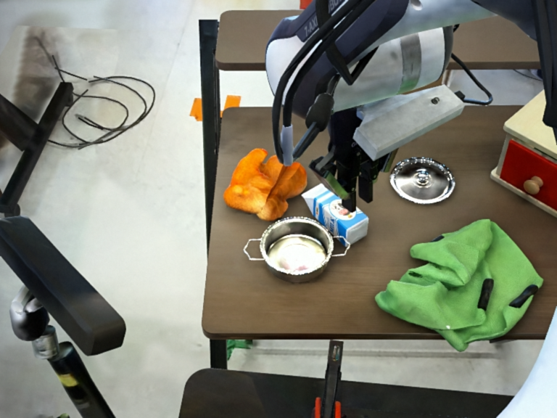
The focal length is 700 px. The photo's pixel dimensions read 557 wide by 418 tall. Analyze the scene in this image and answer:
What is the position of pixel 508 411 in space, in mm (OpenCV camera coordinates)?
(102, 90, 312)

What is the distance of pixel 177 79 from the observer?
2.370 metres

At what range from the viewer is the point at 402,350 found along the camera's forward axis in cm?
168.4

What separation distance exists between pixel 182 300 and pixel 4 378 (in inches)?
17.87

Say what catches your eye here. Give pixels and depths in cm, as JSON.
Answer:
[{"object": "green cloth", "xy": [467, 273], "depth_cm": 92.0}, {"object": "steel pot lid", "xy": [410, 183], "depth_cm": 106.9}]

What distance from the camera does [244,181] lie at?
1020 millimetres

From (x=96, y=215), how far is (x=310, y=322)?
3.980 ft

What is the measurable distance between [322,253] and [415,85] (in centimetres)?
35.7

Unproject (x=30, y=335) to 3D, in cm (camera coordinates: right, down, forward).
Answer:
(-22.4, 11.4, 63.6)

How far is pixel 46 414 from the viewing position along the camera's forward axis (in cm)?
159.7

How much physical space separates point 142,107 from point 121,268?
644mm

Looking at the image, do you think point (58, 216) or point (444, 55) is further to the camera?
point (58, 216)

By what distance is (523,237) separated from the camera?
1000 mm

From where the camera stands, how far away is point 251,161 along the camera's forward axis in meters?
1.047

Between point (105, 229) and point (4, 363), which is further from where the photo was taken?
point (105, 229)

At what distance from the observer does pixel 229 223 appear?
1028 millimetres

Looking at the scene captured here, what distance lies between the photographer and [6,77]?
7.867ft

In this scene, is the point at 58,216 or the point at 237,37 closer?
the point at 237,37
